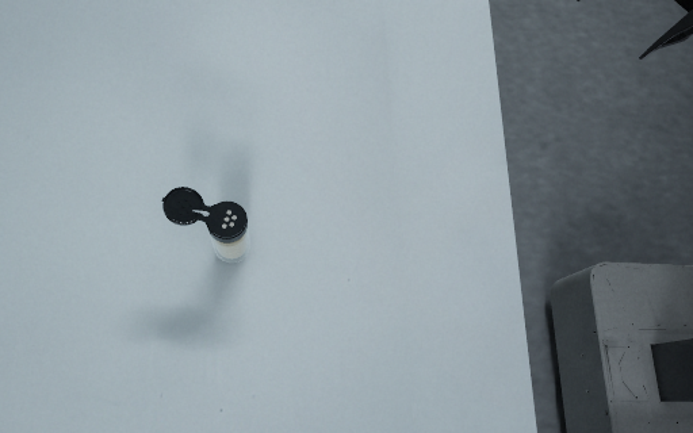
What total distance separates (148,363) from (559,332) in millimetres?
1118

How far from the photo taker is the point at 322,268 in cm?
59.1

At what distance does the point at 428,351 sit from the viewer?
578 millimetres

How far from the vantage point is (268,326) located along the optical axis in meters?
0.562

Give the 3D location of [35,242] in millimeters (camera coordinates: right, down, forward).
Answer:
(-322, 27, 556)

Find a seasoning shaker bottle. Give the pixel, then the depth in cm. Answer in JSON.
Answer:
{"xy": [234, 248], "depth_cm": 52.4}

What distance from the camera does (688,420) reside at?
116.5cm

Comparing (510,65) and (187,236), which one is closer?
(187,236)

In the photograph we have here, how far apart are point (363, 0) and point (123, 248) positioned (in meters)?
0.441

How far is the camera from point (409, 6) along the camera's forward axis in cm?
72.7

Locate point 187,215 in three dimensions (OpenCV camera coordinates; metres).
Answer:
(-0.146, -0.001, 0.492)

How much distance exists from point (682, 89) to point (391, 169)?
1608 mm

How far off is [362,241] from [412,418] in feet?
0.640

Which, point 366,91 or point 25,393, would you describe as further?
point 366,91

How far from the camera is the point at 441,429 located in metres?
0.553

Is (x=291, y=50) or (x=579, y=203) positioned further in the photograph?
(x=579, y=203)

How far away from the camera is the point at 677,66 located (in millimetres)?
1817

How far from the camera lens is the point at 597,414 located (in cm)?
118.8
